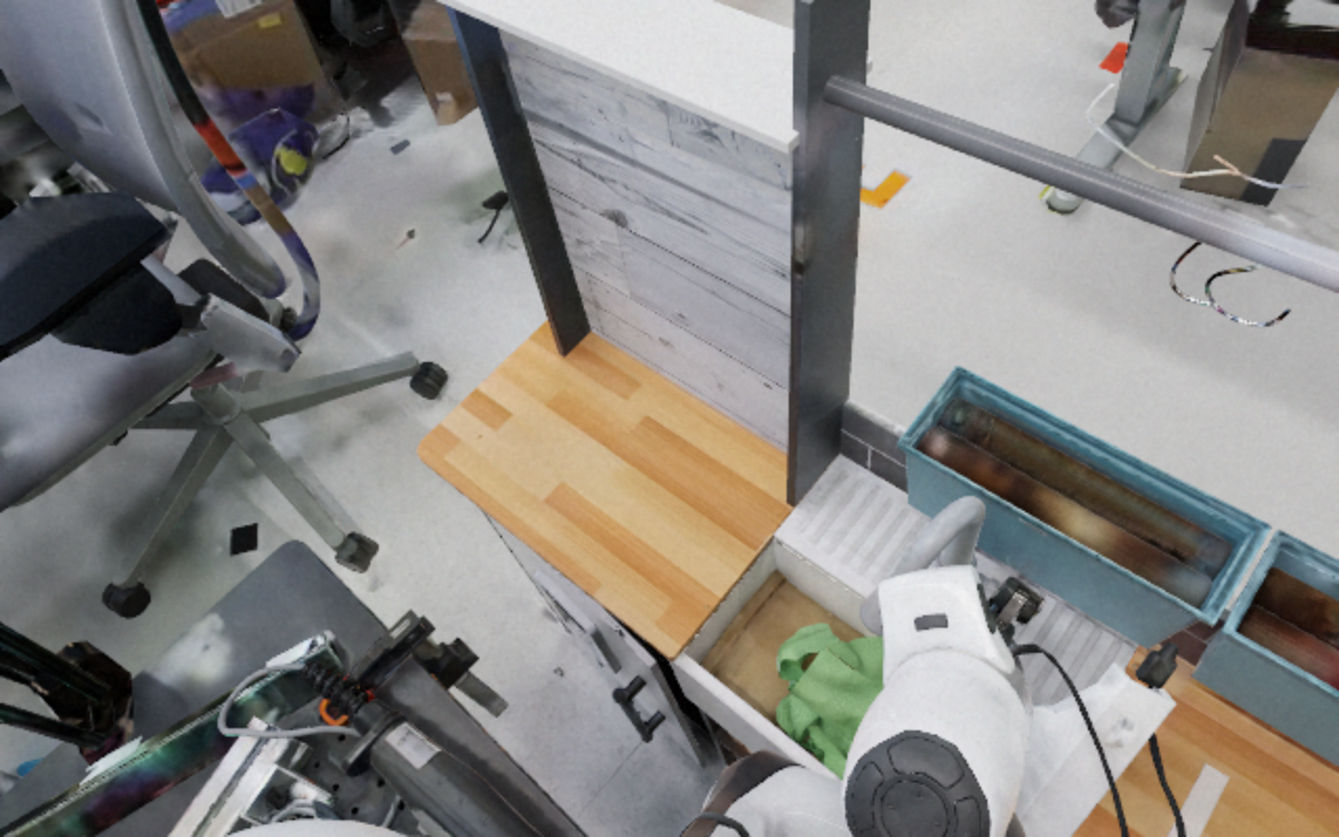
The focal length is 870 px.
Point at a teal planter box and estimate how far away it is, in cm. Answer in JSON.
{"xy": [1038, 511], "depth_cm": 70.2}
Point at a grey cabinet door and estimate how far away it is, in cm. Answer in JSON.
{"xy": [595, 639], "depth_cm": 99.1}
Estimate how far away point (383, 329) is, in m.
1.902
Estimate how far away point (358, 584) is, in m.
1.571
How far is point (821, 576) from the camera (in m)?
0.880
